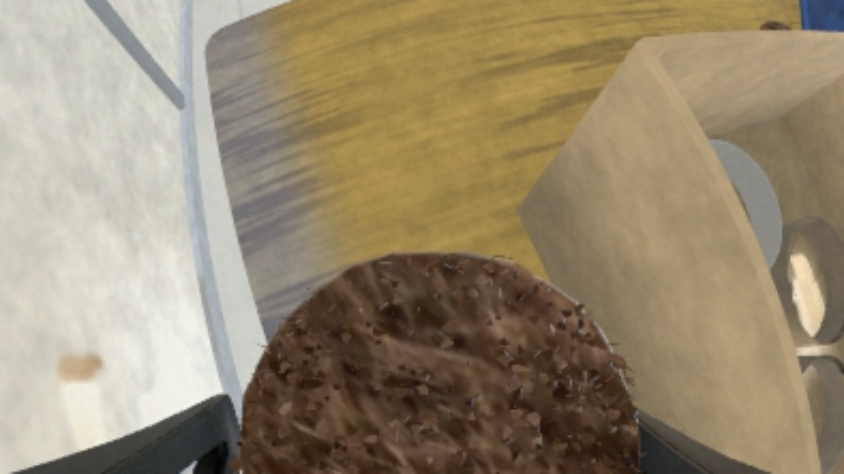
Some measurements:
- Teleop check — nudging the hand 6 cm forward, would it still be short of the plastic ring at pixel [832, 249]?
- yes
- wrist camera vertical offset from the gripper's centerline to the plastic ring at pixel [832, 249]
Answer in a sentence.
- Looking through the wrist camera, the vertical separation between the gripper's forward line and the plastic ring at pixel [832, 249] is 0.3 cm up.
- Are my fingertips within 70 cm of pixel [821, 185]?
- yes
- which direction should the robot hand go, and how much, to face pixel [827, 410] straight on
Answer in a sentence.
- The end effector points straight at pixel [827, 410] after shifting 28.7 cm to the right and 10.0 cm down.
- how far in front of the tool tip is pixel [800, 333], along the approach
Answer in a sentence.
- Only counting the approach direction, pixel [800, 333] is forward of the fingertip plane by 8.7 cm.
- Should you shift left or right to be lined up with pixel [800, 333]? Answer in a sentence.
- To grasp pixel [800, 333], the jaws have to slide right.
- Must the end effector translate rightward to align with the plastic ring at pixel [832, 249]?
- yes
